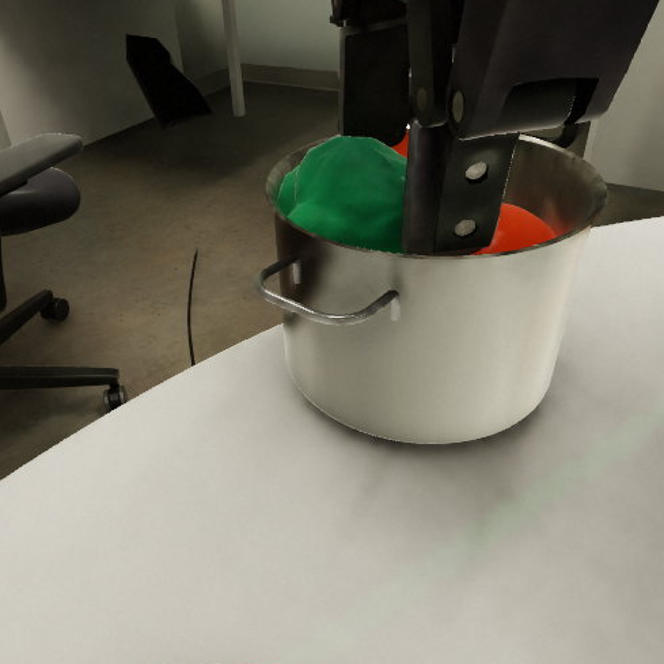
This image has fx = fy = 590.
- range the small silver pot near (475, 318) to the point at (98, 330): 137.2 centimetres
- measured depth of the small silver pot near (475, 318): 15.2 centimetres
- the point at (341, 489) depth from viewpoint: 17.0 centimetres
- sensor-to-point at (460, 227) distance: 13.8 centimetres
- the point at (98, 330) depth from viewpoint: 138.6 centimetres
- the point at (469, 197) depth value: 13.2 centimetres
- Euclidean distance the point at (469, 197) to the point at (460, 227): 0.8 centimetres
